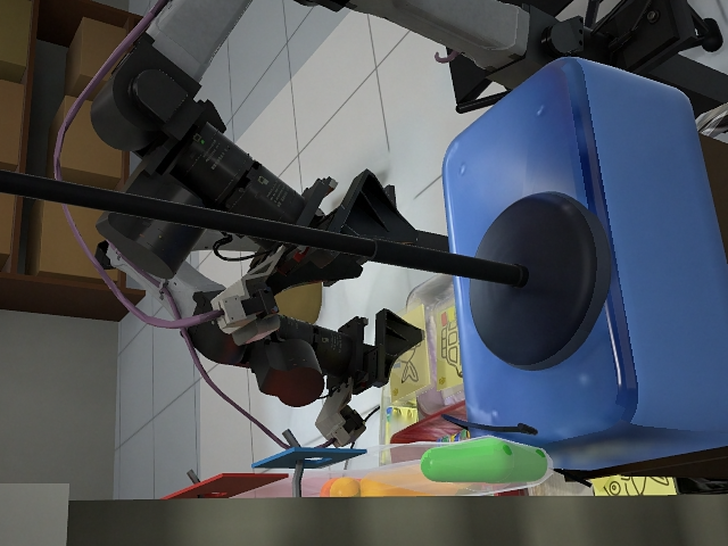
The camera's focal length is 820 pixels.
Q1. How far into the scene is the packaged green toy seen at <428, 476>, counting from the camera?
A1. About 442 mm.

Q2. How far into the scene is the point at <236, 331>, counting from the camera?
A2. About 672 mm.

Q3. How far into the scene is the point at <178, 179>, counting from the camera?
A3. About 666 mm.

Q4. How far into the scene is the point at <560, 440>, counting from the camera?
A4. About 493 mm.

Q5. How far into the scene is the point at <660, 8>, counting from the camera?
A5. About 893 mm.

